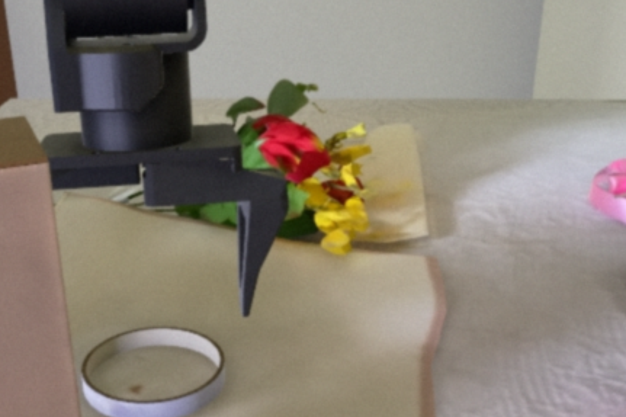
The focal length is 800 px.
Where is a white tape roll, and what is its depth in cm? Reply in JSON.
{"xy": [125, 340], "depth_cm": 48.5}
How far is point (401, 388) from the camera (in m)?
0.442
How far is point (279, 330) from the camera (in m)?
0.504
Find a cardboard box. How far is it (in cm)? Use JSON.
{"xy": [15, 390], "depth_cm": 30.2}
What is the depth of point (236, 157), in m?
0.390
